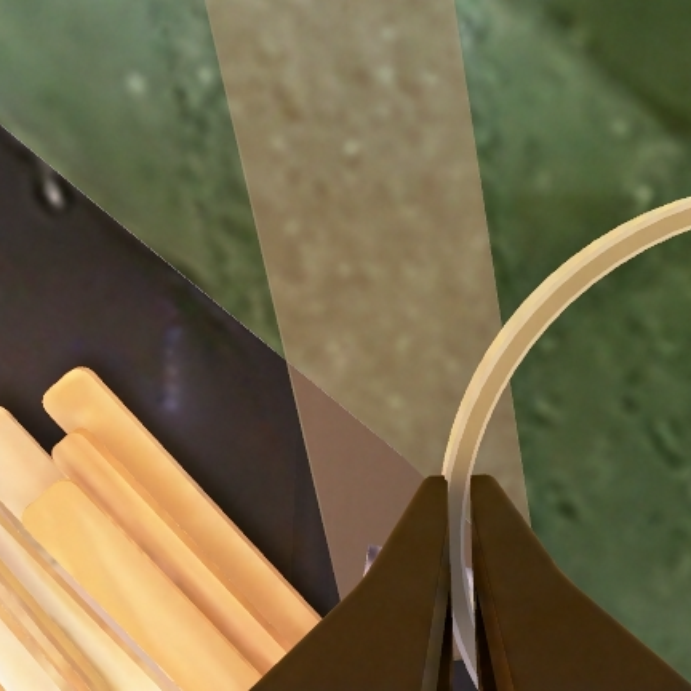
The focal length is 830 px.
The gripper needs to line up with the plain wooden stick at (75,517); what side-to-side move does that take? Use a full sentence.
The left/right displacement of the plain wooden stick at (75,517) relative to the tool tip is 6.7 cm to the left.
Along the approach direction, how far is the plain wooden stick at (75,517) past the fingertips? Use a full sentence.
For the fingertips to be even with the plain wooden stick at (75,517), the arm must advance 2.1 cm.
